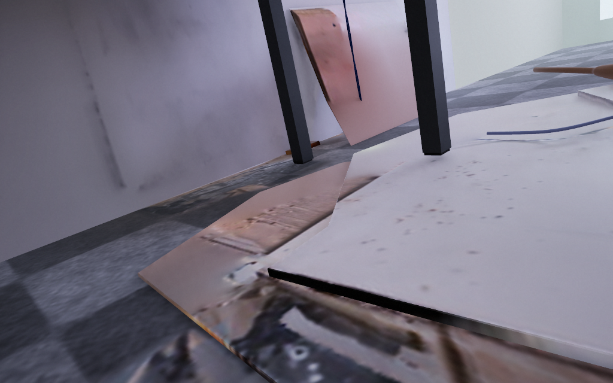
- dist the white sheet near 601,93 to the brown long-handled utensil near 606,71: 0.203 m
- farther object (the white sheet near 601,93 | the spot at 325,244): the white sheet near 601,93
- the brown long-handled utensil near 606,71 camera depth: 1.159 m
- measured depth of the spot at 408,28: 0.748 m
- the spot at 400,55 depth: 1.528 m
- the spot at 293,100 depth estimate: 1.066 m
